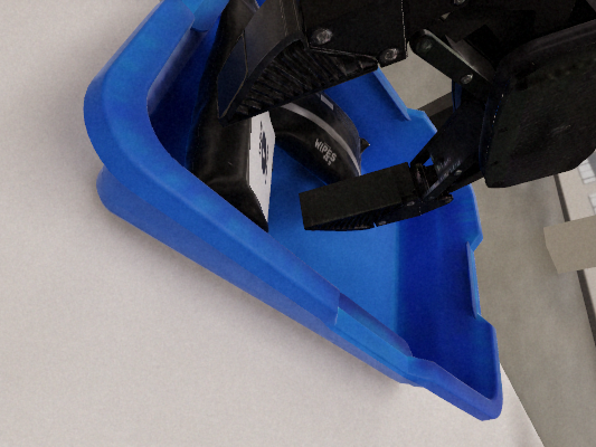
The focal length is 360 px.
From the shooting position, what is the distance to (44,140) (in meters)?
0.161

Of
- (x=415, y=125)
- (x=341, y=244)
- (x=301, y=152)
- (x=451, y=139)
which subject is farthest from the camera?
(x=415, y=125)

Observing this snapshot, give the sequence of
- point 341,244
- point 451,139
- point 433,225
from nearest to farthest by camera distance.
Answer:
point 451,139 → point 341,244 → point 433,225

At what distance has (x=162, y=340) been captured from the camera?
174 millimetres

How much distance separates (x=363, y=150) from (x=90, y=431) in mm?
298

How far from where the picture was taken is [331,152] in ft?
0.914

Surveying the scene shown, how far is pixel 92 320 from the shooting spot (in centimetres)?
15.4

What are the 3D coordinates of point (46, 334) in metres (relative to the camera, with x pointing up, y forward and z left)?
(-0.043, 0.141, 0.097)

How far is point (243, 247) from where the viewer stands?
12.4 cm

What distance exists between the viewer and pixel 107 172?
0.477ft

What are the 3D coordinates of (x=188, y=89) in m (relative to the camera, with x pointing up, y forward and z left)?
(0.084, 0.230, 0.069)

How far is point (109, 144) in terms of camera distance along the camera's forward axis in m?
0.102

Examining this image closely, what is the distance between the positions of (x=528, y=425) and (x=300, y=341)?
0.524m

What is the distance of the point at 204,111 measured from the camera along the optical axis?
0.154 meters

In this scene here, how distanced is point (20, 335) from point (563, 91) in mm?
214

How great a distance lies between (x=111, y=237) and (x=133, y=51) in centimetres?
9.0

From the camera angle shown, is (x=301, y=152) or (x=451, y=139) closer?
(x=451, y=139)

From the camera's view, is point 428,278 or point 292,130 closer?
point 292,130

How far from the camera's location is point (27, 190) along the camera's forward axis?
0.150 metres

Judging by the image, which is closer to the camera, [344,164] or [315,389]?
[315,389]

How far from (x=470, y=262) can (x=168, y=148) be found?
0.910ft

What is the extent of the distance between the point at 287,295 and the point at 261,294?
6.0 centimetres

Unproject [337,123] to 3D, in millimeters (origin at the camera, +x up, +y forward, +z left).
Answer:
(80, 291, -32)
